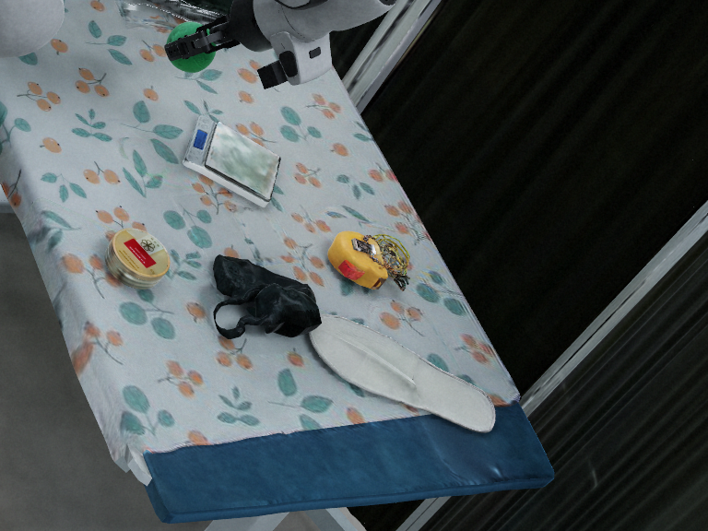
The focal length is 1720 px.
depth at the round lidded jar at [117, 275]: 1.98 m
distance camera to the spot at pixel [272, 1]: 1.98 m
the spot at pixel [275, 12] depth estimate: 1.98 m
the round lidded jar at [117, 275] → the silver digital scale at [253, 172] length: 0.32 m
